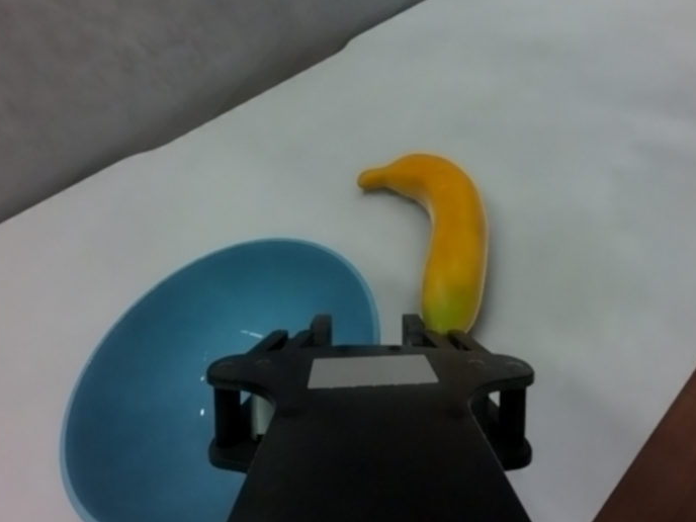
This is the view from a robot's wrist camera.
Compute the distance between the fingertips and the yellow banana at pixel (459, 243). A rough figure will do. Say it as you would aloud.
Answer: four inches
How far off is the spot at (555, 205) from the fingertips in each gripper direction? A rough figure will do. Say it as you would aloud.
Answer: right: six inches, up: two inches, forward: five inches
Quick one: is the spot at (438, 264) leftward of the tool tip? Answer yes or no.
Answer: no
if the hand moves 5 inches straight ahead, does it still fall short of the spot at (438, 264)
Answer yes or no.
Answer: no
